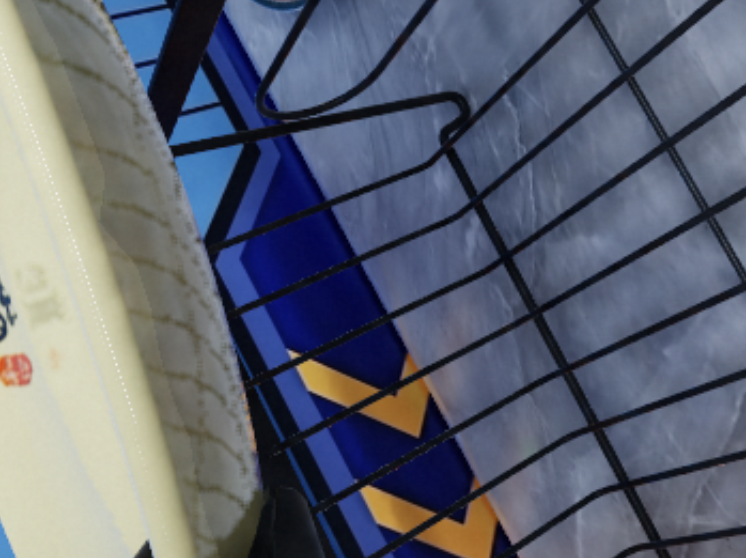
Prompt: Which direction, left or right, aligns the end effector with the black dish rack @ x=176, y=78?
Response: left

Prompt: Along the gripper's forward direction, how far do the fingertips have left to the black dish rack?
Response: about 21.6 cm

